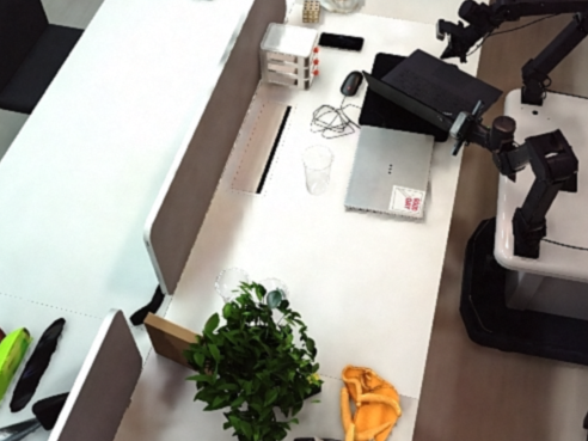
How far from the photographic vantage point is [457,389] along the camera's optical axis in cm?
265.0

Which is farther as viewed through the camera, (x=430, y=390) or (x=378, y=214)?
(x=430, y=390)

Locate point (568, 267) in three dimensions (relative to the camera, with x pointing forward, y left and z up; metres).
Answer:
(2.067, -0.760, -0.129)

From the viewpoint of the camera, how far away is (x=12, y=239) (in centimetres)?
214.8

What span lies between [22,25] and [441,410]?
7.091ft

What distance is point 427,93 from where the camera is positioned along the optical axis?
95.11 inches

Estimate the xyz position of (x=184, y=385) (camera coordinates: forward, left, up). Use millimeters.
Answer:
(1885, 280, -421)

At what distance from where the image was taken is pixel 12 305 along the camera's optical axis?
2.024 m

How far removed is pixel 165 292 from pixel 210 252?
20.4 cm

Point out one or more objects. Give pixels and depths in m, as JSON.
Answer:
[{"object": "silver laptop", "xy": [398, 182], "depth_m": 2.216}, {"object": "orange cloth", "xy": [360, 384], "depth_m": 1.841}, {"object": "plant", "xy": [234, 350], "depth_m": 1.725}]

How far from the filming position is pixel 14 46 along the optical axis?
284.7 cm

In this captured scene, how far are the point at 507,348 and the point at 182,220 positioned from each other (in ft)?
4.448

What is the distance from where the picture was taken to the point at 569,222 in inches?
84.49

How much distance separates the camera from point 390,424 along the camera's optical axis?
5.945 feet

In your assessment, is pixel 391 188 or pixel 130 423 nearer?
pixel 130 423

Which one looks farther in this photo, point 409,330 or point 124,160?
point 124,160

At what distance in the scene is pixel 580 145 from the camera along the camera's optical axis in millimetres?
2311

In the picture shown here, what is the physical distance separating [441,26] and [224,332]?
1151 mm
